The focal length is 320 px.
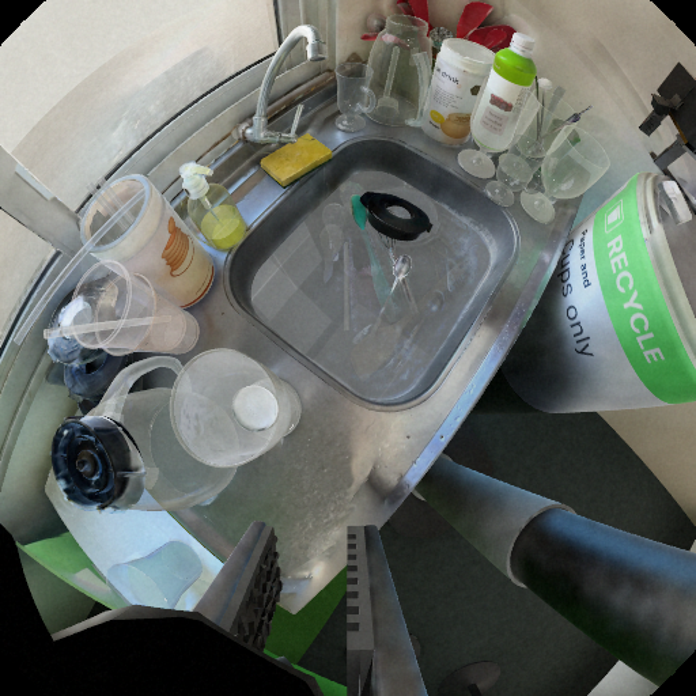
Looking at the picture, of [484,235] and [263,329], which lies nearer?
[263,329]

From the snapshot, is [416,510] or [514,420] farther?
[514,420]

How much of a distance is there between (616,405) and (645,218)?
36.6 centimetres

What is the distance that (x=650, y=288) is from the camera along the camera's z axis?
0.282 meters

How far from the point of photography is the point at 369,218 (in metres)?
0.540

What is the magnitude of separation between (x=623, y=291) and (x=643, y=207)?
140 millimetres

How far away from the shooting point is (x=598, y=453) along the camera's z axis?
1261 mm

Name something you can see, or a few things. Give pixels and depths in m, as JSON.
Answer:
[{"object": "dark grey sink basin", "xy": [490, 215], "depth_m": 0.508}, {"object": "yellow soap bottle", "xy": [211, 214], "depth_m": 0.358}, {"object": "tall clear jar", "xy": [393, 84], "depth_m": 0.410}]

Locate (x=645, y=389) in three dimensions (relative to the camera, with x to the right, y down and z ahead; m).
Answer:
(0.491, 0.068, 0.358)

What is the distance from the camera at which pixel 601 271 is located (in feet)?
1.233

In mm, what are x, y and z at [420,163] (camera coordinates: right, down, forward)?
(135, -343, 512)

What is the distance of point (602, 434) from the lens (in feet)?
4.204

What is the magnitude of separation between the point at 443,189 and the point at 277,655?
196.0 cm

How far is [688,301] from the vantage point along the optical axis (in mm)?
251

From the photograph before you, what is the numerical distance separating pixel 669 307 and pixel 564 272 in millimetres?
232

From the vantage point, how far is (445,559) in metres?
1.160

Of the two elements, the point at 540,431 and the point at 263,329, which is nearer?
the point at 263,329

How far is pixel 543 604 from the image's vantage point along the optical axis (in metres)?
1.088
